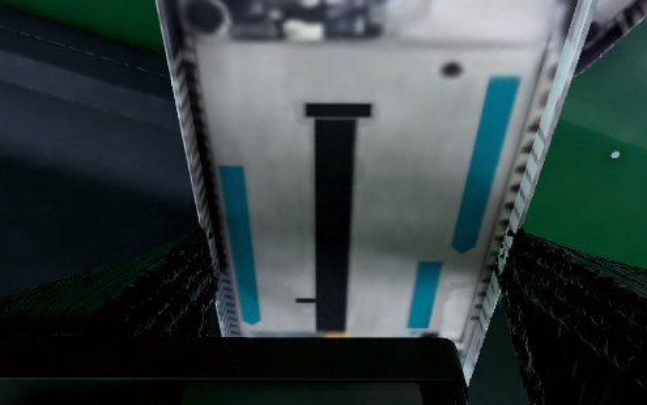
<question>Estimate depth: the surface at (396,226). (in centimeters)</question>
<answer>16.4 centimeters</answer>
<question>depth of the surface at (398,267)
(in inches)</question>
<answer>6.9 inches</answer>
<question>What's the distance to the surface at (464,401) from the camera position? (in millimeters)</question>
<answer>81 millimeters</answer>
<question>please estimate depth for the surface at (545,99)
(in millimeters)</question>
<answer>135 millimeters</answer>
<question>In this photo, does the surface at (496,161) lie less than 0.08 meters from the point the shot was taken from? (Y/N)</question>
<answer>N</answer>
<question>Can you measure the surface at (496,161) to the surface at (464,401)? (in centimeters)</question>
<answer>7.7 centimeters</answer>
